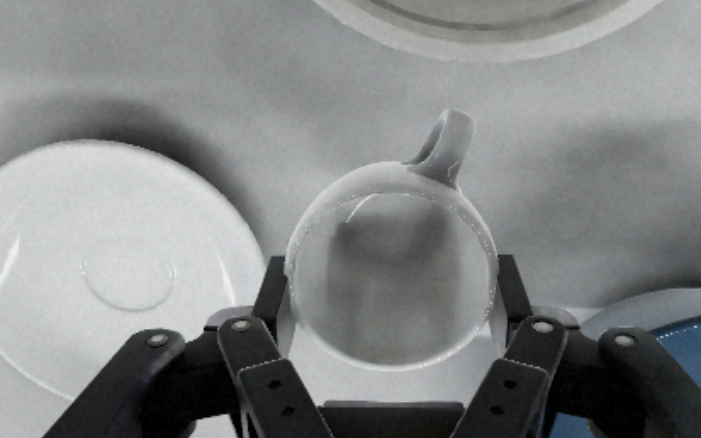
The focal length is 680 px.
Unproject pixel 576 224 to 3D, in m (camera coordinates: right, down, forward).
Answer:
(0.092, 0.002, 0.270)

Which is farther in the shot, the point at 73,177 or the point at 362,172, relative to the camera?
the point at 73,177

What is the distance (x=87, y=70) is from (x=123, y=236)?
2.60 inches

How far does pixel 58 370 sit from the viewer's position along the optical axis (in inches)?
11.59

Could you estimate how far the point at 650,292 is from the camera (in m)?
0.272

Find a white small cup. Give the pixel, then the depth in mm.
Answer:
(406,247), 241 mm

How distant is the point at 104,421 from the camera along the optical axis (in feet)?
0.452

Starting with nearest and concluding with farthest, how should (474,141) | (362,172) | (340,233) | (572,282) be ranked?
(362,172), (340,233), (474,141), (572,282)

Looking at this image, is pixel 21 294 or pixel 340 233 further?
pixel 21 294

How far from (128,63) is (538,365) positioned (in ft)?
0.612

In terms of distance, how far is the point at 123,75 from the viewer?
0.258 meters

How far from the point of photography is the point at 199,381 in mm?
164

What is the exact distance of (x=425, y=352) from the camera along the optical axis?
20.8 cm

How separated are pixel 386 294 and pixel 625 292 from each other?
0.377 feet

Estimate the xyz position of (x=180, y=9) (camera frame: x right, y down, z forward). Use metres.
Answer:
(-0.060, -0.075, 0.247)

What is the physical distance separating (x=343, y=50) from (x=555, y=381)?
0.469 feet

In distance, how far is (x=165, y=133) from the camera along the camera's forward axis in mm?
266

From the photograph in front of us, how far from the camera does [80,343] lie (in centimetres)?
29.7
